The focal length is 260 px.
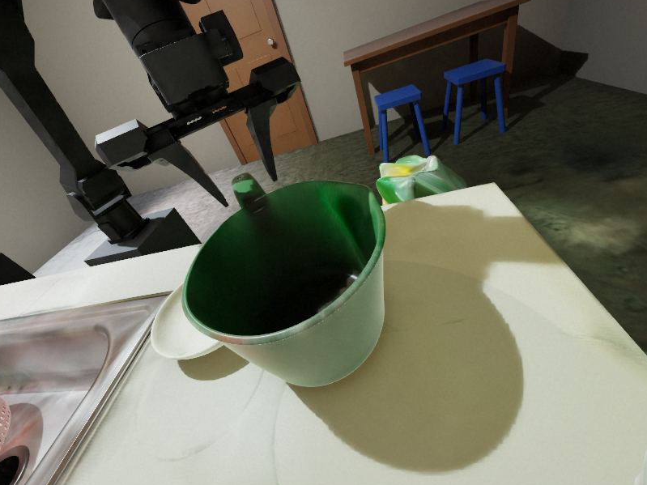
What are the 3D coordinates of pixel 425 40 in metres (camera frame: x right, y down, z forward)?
(0.645, -1.321, 1.617)

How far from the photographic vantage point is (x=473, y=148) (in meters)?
1.762

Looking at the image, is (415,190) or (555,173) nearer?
(415,190)

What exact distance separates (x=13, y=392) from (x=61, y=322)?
0.261m

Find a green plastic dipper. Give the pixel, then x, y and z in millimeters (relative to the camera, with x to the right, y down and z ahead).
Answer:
[291,272], at (-37, 30, 287)

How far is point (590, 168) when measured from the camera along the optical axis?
132.8 cm

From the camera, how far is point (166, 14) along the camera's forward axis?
193mm

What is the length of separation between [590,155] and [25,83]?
2105mm

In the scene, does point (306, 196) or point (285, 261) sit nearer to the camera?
point (306, 196)

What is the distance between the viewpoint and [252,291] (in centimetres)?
25.3

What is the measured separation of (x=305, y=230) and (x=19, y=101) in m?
0.450

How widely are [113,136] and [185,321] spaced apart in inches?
7.66

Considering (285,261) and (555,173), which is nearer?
(285,261)

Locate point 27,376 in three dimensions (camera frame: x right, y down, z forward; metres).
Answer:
(-0.545, 0.240, 0.475)

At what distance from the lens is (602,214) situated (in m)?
1.122

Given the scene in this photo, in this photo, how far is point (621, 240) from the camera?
1.024m

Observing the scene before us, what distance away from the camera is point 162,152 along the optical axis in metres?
0.212

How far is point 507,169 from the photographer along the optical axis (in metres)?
1.503
